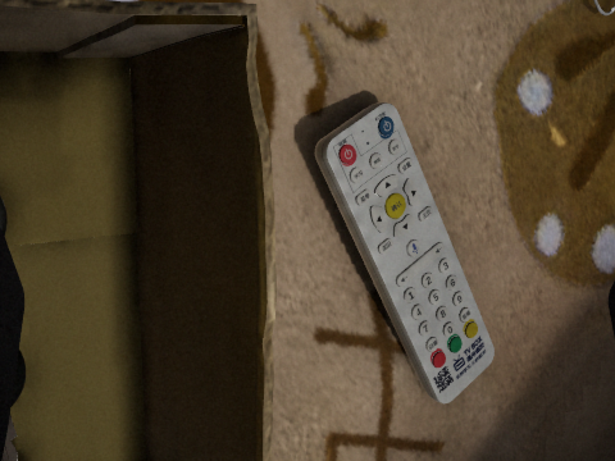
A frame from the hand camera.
The range offset of the white tv remote @ (423, 263) beyond the surface at (105, 436) is 0.054 m.
Measured from the camera, the surface at (598, 223) is 0.439 m away.
The distance from the camera to the surface at (221, 240) is 0.213 m.
Relative to the surface at (64, 174), the surface at (587, 191) is further back by 0.163 m.
The camera's distance to the surface at (463, 211) comes out to 0.379 m.
